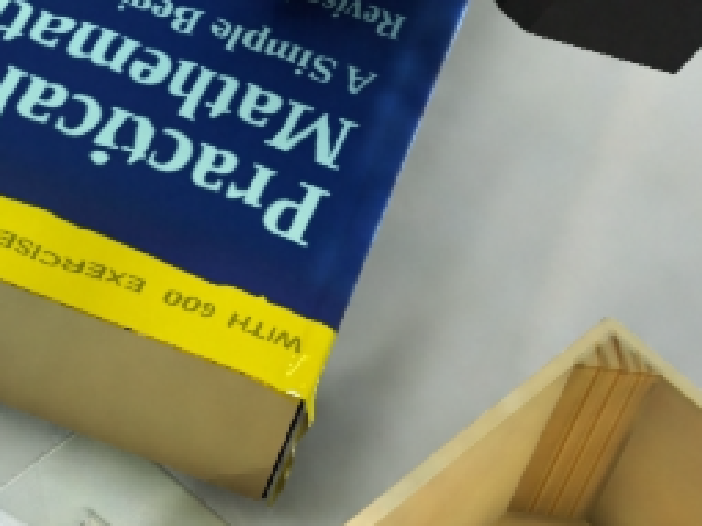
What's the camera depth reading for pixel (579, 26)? ~703 millimeters.
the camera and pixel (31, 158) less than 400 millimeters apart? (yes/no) No.
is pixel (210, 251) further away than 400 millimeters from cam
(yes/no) Yes.
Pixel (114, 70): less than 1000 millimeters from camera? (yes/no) Yes.
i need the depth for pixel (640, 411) ~737 millimeters.
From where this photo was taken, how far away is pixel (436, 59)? ~803 millimeters.
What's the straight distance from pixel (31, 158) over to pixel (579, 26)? ~136 millimeters.
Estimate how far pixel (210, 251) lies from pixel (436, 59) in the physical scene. ~96 millimeters.
